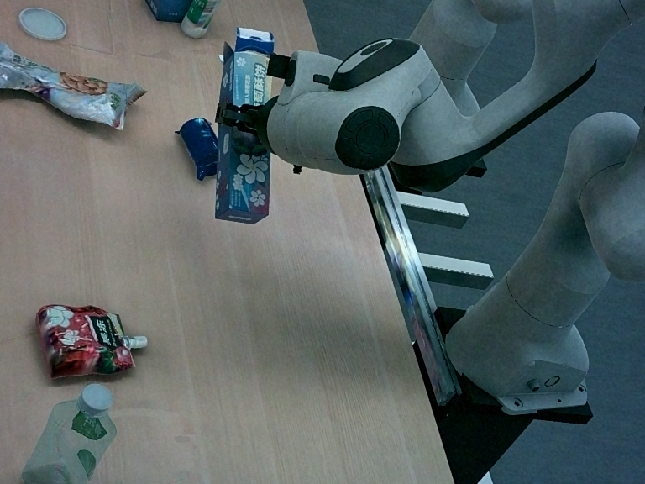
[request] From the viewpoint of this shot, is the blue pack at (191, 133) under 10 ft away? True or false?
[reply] True.
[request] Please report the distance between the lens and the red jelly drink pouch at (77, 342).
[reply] 5.1 ft.
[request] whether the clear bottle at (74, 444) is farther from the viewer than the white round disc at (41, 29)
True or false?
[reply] False.
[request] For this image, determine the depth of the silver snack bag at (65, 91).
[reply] 6.1 ft.
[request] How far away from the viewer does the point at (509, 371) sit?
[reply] 5.9 ft.
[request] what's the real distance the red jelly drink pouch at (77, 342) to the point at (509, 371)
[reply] 1.9 ft.
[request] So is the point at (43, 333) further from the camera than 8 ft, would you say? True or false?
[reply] False.
